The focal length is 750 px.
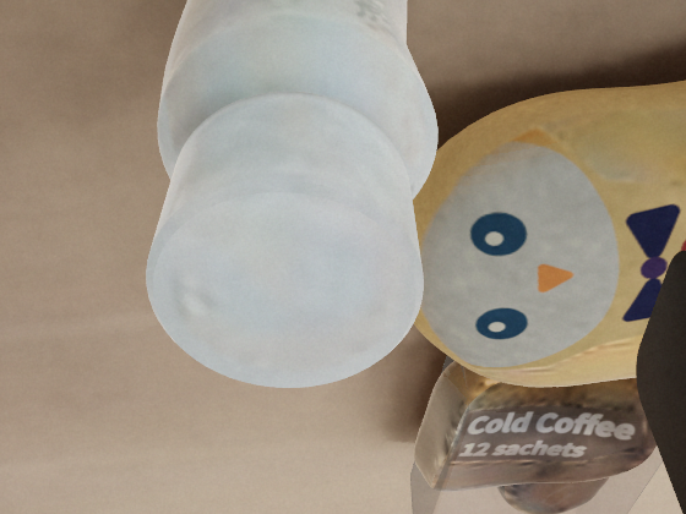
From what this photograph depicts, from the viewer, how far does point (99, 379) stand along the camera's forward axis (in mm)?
333

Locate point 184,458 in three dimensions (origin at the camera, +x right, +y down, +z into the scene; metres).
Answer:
(-0.078, 0.099, 0.368)

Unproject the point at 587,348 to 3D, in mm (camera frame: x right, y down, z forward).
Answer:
(76, 28, 230)

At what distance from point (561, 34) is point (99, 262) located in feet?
0.611

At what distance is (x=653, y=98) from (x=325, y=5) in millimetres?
114

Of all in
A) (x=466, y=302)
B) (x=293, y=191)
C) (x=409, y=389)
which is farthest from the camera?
(x=409, y=389)

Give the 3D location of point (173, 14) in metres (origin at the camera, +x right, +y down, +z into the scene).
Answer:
(-0.052, -0.074, 0.227)

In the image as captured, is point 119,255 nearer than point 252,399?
Yes

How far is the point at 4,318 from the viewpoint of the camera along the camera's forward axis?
0.310m

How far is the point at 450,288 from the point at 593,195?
0.052 metres

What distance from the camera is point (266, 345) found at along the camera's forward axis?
10.6cm

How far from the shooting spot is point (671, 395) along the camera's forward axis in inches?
3.08

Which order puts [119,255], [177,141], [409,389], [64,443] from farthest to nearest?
[64,443], [409,389], [119,255], [177,141]

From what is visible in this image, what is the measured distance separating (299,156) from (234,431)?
281 mm

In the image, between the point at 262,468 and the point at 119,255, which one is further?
the point at 262,468

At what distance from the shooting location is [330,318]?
0.336 feet

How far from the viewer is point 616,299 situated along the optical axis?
8.37 inches

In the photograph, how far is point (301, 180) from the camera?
0.090m

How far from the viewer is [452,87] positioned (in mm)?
240

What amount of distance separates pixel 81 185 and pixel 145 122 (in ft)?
0.122

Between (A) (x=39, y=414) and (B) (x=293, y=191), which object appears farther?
(A) (x=39, y=414)

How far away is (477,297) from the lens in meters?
0.224
